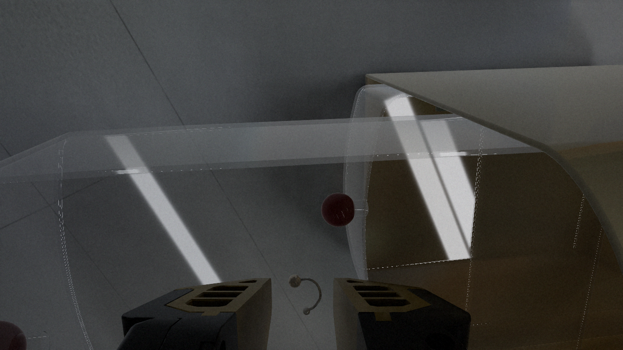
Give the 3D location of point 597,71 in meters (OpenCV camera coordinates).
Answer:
(0.145, -0.053, 0.226)

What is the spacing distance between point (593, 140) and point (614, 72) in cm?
16.1

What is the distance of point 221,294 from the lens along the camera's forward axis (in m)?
0.129

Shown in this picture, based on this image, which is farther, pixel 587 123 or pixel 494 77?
pixel 494 77

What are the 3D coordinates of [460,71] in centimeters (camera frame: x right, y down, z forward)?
(8.0, -5.5, 24.0)

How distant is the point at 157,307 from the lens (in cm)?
10.7

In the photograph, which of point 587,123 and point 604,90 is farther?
point 604,90

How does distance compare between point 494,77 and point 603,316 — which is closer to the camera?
point 494,77

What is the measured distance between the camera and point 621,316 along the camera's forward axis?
230 millimetres

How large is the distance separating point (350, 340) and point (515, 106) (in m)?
0.084

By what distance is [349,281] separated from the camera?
0.154 metres

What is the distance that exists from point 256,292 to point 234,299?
0.044ft

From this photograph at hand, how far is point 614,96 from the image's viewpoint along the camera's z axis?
149 mm

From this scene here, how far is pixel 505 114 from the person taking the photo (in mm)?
124

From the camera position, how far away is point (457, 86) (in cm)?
18.3

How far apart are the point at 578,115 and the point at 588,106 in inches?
0.64

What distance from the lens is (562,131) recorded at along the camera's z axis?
103 millimetres
